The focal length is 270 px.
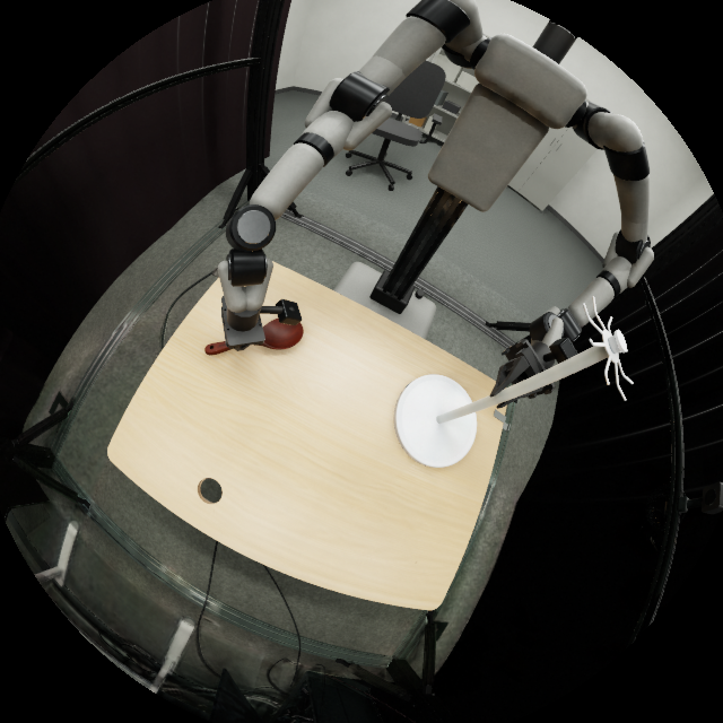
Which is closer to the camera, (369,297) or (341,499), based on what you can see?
(341,499)

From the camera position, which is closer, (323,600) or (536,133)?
(536,133)

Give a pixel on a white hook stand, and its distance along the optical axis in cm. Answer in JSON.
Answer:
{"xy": [436, 426], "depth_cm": 55.4}

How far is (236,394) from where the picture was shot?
0.485 m

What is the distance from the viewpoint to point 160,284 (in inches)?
43.78

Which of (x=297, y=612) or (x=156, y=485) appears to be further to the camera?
(x=297, y=612)

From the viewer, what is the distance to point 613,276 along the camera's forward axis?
367 millimetres

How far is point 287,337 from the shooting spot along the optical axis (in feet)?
1.791

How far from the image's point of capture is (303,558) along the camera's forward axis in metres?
0.402

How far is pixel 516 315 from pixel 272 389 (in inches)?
71.26

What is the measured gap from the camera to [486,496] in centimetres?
114.9

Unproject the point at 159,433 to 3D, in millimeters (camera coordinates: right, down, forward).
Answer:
(-396, 141, 413)

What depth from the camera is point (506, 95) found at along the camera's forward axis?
26.2 centimetres

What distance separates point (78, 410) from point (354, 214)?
79.81 inches

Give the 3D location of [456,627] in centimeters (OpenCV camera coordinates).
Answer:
(50.1, 139.7, 85.3)

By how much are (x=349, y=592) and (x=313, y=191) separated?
2.125m

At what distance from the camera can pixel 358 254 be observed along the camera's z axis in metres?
1.507

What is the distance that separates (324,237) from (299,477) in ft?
4.655
